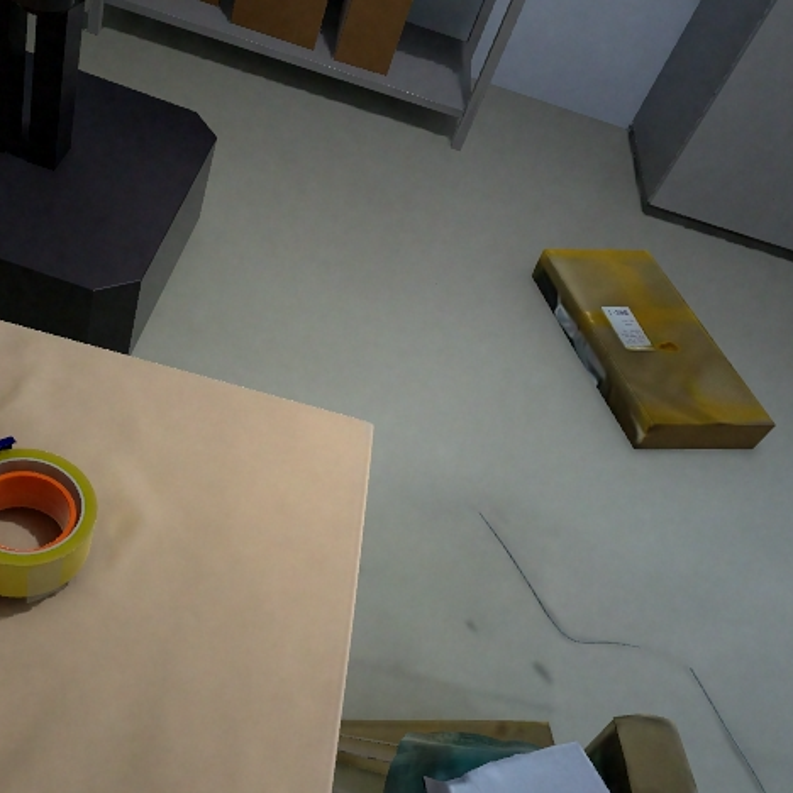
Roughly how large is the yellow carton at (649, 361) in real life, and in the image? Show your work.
Real size ≈ 58.2 cm
Edges: (567, 249), (713, 448)
Size in the image = √((713 - 567)² + (448 - 249)²) = 247 px
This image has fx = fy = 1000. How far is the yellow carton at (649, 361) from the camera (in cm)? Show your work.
Depth = focal length × real size / size in the image = 1000 × 58.2 / 247 = 235.6 cm
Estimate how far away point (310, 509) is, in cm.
81.3
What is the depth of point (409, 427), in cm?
197.2
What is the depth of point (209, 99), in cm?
253.6
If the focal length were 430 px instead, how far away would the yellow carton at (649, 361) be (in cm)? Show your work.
Depth = focal length × real size / size in the image = 430 × 58.2 / 247 = 101.3 cm
